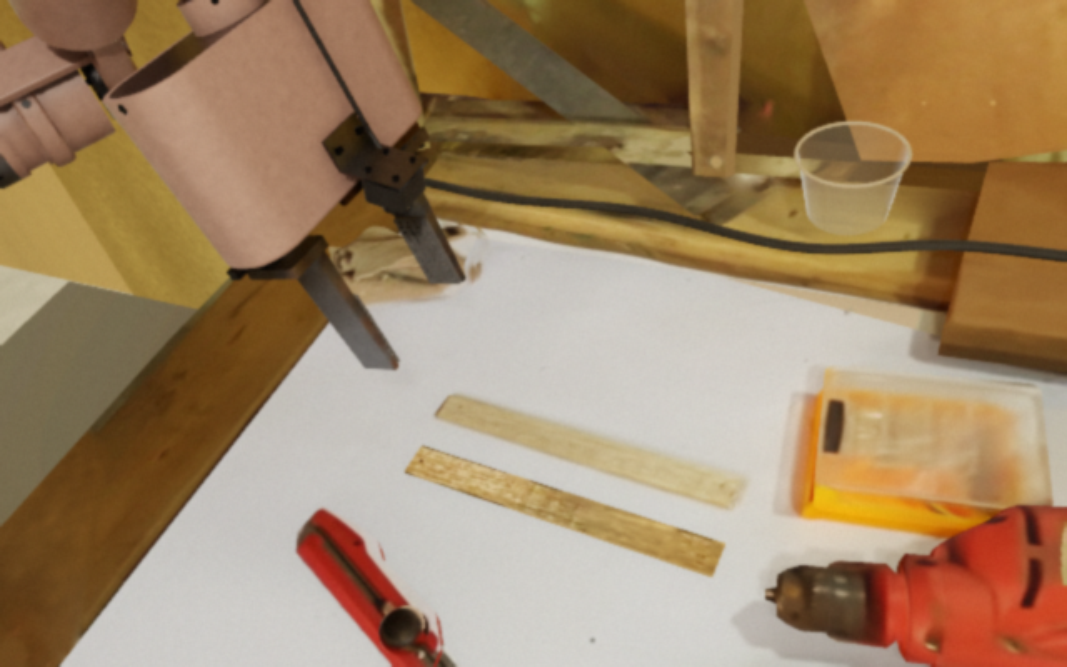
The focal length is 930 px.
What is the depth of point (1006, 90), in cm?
63.5
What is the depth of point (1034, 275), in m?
0.58
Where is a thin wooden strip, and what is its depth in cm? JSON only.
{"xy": [622, 457], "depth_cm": 57.9}
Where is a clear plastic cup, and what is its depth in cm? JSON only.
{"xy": [854, 155], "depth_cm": 68.6}
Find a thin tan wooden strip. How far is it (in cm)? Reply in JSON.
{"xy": [537, 499], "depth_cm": 56.8}
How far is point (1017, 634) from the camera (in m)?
0.42
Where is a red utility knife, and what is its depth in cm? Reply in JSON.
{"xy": [369, 599], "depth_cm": 52.6}
